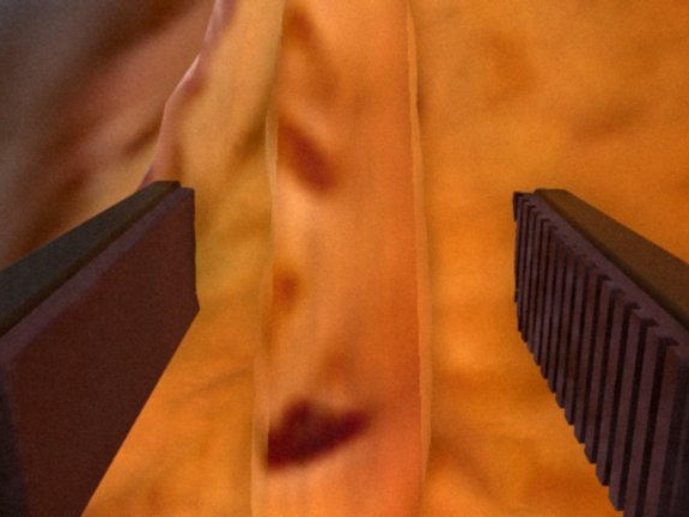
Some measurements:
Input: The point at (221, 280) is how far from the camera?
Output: 5 inches.
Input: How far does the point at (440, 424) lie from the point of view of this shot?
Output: 5 inches.
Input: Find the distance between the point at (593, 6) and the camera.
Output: 4 inches.
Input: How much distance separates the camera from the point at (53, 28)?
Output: 4 inches.
